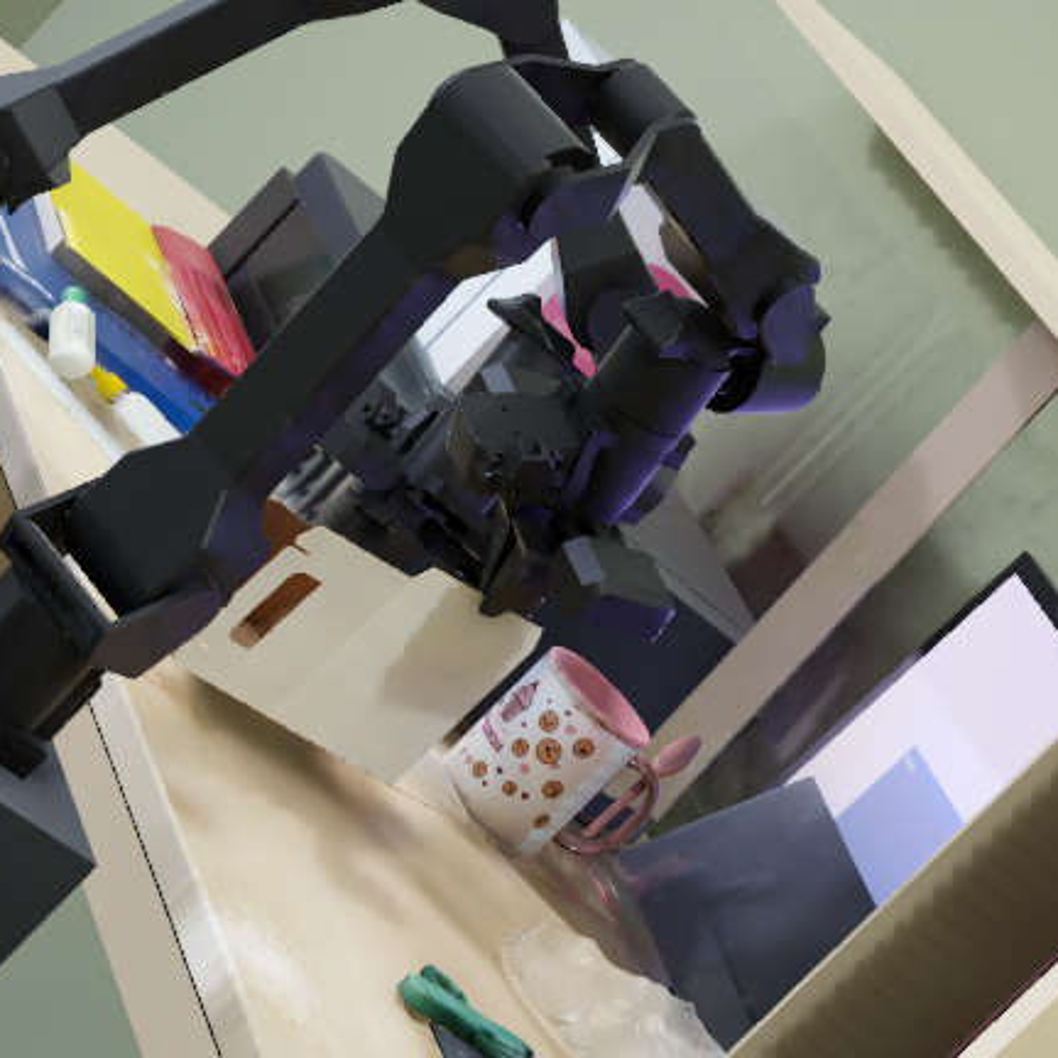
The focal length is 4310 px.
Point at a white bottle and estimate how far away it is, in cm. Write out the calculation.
Pixel: (74, 322)
Edge pixels: (72, 301), (72, 379)
Size in pixels = 379 - 301 = 78 px
Actual size ≈ 5.0 cm
Depth = focal length × actual size / size in pixels = 4310 × 5.0 / 78 = 276.3 cm
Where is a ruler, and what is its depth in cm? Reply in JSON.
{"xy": [15, 346], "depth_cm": 266.6}
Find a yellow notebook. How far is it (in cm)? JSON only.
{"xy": [79, 206], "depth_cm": 288.6}
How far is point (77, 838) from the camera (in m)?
2.07
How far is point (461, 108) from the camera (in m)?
1.99
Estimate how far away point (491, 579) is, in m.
2.32
